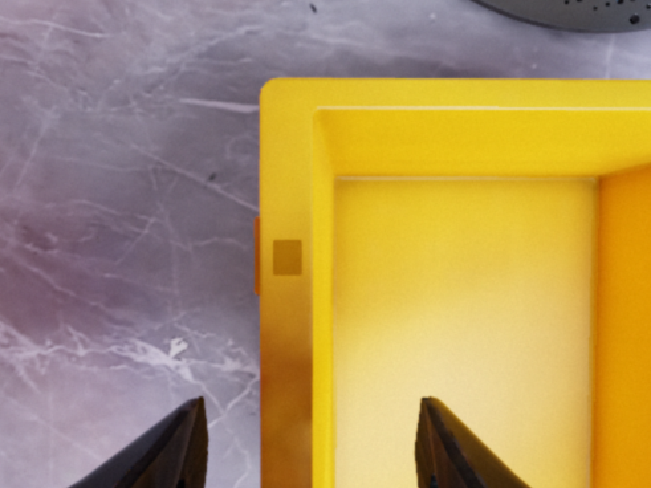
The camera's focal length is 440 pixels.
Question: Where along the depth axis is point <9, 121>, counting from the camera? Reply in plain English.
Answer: 165 mm, roughly.

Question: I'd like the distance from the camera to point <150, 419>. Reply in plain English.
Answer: Estimated at 169 mm.

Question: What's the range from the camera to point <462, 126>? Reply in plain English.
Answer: The camera is 93 mm from point <462, 126>.

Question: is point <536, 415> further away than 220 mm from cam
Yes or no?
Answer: No

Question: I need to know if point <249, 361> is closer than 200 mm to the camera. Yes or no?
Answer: Yes

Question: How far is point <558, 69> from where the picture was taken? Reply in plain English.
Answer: 159 mm.

